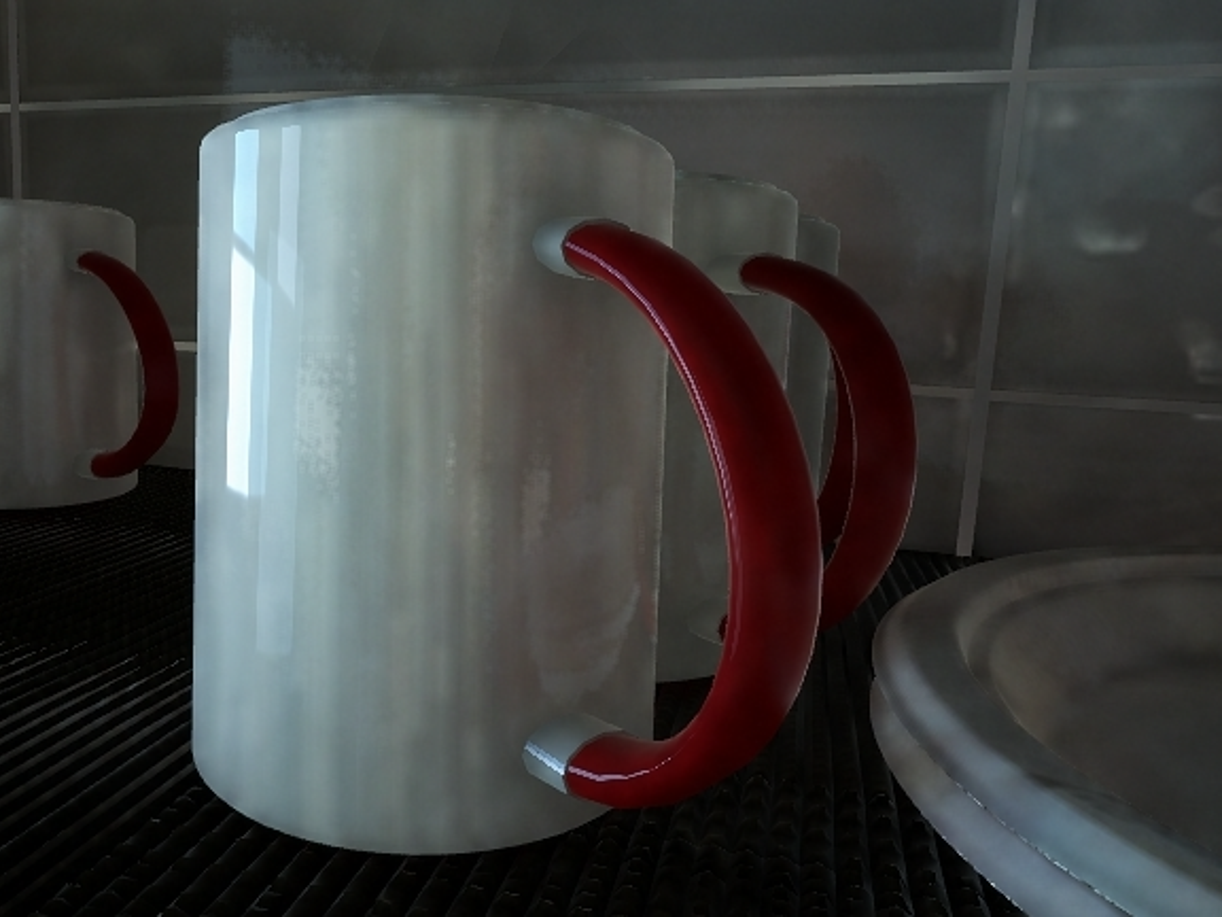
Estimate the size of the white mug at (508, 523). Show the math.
True span ≈ 10.5 cm
Edges: (508, 100), (508, 846)
Apparent span = 846 - 100 = 746 px
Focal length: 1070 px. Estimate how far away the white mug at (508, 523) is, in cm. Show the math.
Depth = focal length × true span / apparent span = 1070 × 10.5 / 746 = 15.1 cm
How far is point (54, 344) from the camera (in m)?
0.369
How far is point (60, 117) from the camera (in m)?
0.471
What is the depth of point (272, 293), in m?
0.151
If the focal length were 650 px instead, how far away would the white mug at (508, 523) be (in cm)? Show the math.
Depth = focal length × true span / apparent span = 650 × 10.5 / 746 = 9.1 cm
